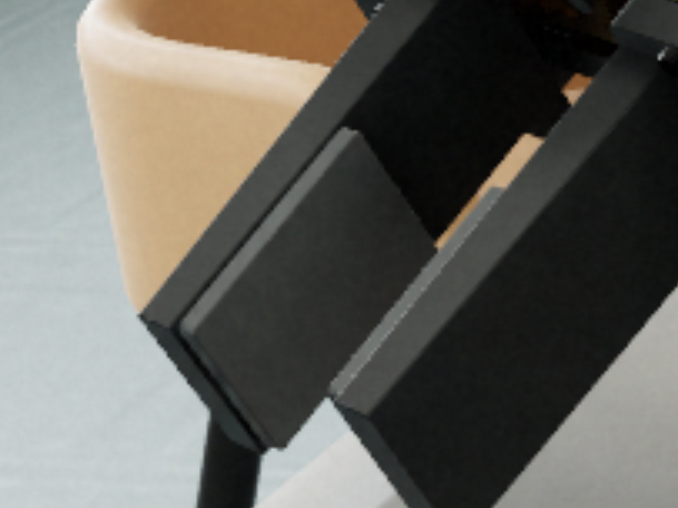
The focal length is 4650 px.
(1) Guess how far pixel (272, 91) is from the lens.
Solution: I'd estimate 211.1 centimetres.
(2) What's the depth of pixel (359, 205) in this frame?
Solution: Pixel (359, 205) sits about 62.1 centimetres away.
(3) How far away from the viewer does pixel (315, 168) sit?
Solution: Looks like 61.6 centimetres.
